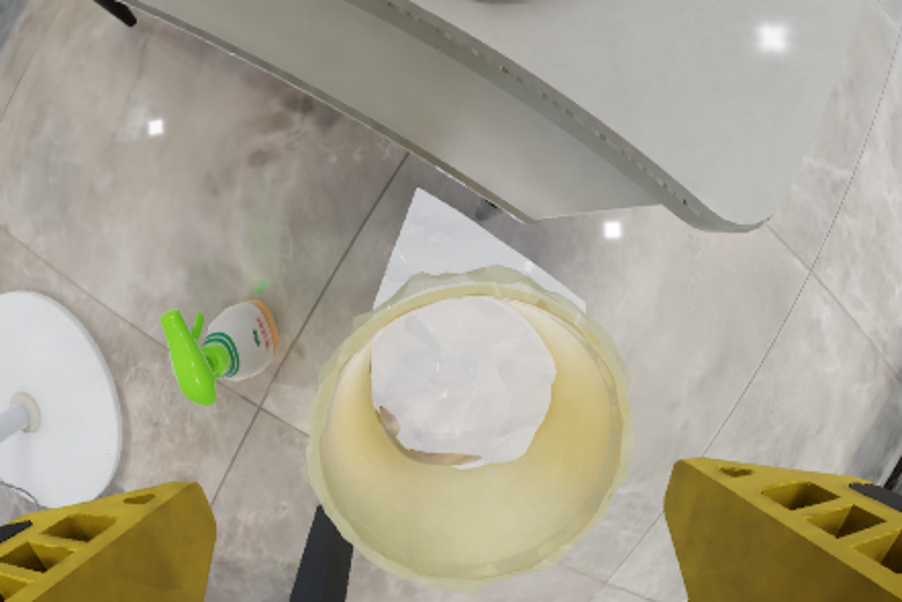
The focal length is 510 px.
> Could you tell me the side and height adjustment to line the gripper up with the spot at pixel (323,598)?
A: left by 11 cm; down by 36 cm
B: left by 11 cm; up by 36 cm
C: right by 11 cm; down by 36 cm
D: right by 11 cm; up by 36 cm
A
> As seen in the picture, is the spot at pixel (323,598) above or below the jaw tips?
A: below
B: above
A
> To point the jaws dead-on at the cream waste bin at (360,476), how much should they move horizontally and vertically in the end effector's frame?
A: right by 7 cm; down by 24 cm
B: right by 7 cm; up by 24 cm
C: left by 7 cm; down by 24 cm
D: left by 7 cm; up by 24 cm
C
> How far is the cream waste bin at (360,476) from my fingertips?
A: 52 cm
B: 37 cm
B
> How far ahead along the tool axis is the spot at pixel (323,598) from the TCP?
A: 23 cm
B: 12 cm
A
